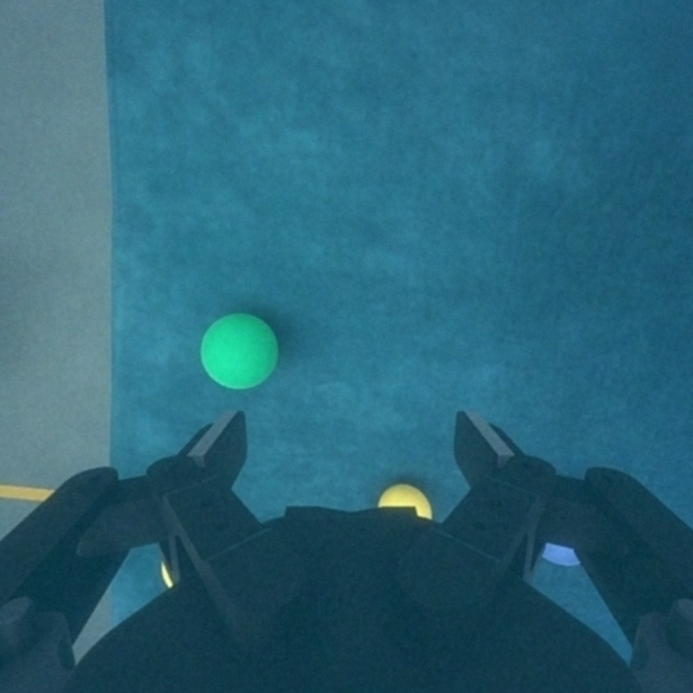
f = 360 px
range to the point at (358,100):
0.29 m
distant one of the large green ball at (250,344), the point at (196,621):
the large green ball at (250,344)
nearer the camera, the point at (189,682) or the point at (650,365):
the point at (189,682)
the point at (440,225) distance from lens:
0.31 m
distance from camera to the point at (295,474):
0.36 m
camera range to the point at (325,495):
0.37 m
